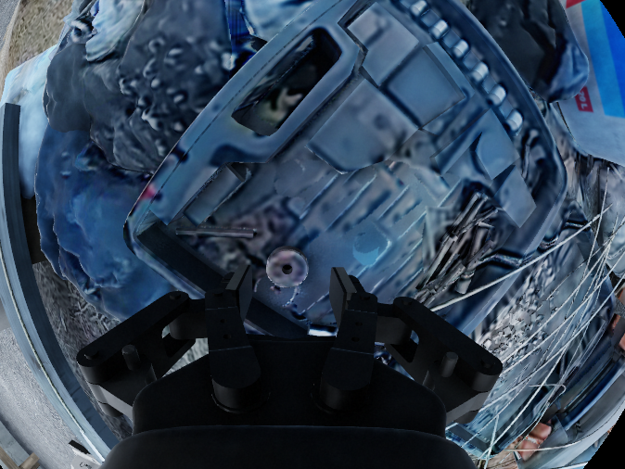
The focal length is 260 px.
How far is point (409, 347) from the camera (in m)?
0.100
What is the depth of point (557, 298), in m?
0.199
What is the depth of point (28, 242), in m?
0.229
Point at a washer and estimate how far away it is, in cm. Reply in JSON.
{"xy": [288, 259], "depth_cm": 19.2}
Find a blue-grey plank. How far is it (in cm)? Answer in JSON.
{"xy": [23, 263], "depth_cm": 20.7}
